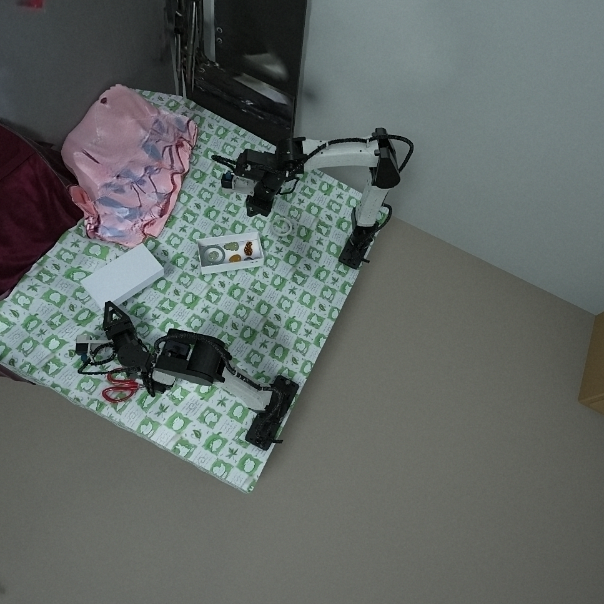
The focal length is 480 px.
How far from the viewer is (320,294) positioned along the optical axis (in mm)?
1474

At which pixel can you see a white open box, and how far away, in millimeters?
(208, 269), 1420 millimeters

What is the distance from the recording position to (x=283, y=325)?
55.71 inches

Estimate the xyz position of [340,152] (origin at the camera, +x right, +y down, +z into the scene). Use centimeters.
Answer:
(9.2, -35.3, 112.8)

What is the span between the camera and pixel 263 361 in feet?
4.469

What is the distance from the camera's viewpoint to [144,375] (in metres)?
1.146

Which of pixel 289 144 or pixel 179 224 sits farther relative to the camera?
pixel 179 224

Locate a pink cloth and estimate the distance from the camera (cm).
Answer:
(122, 203), 147.1 cm

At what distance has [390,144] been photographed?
1167 millimetres

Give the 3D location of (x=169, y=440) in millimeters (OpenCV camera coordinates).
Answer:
(-343, 360, 1240)

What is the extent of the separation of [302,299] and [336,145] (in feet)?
1.622

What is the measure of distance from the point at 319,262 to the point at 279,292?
0.557 ft

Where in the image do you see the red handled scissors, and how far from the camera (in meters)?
(142, 386), 1.279 meters

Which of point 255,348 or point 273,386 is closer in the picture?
point 273,386

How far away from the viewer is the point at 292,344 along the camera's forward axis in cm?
139.6

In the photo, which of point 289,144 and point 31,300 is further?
point 31,300

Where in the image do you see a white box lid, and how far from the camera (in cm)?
[112, 286], 124.0 cm

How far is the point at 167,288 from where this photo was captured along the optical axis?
4.614ft

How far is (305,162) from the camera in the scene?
1.116 m

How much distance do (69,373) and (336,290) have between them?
0.792 meters

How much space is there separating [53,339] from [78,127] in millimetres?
737
